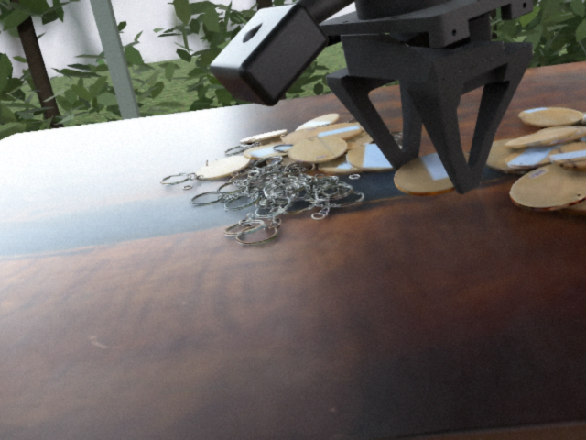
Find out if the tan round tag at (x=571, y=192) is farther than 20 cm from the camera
Yes.

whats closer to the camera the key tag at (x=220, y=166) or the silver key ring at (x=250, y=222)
The silver key ring.

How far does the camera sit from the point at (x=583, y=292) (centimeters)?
20.6 cm.

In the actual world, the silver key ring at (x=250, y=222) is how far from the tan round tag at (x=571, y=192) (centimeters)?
19.2 cm.

